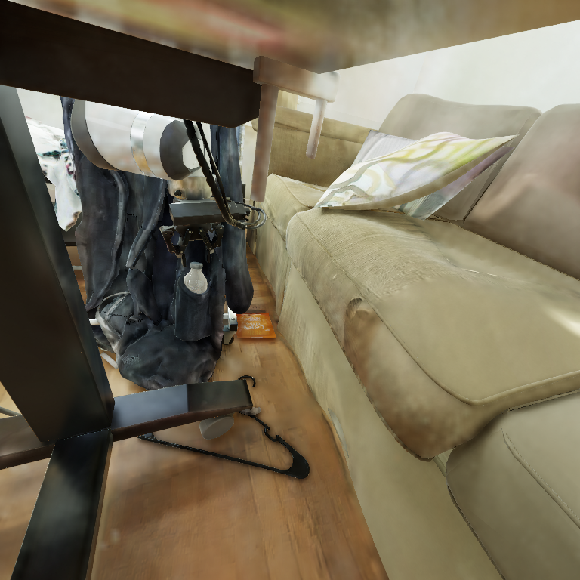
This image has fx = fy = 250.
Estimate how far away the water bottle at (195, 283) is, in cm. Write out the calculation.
Physical span ≈ 6.5 cm
Opposite edges: (190, 270), (200, 293)
Apparent span = √((200 - 190)² + (293 - 270)²) = 25 px
Distance from the camera = focal length × physical span / apparent span = 250 × 6.5 / 25 = 65.0 cm
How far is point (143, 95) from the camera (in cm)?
22.8
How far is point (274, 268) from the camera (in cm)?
106.3
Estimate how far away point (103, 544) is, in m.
0.43
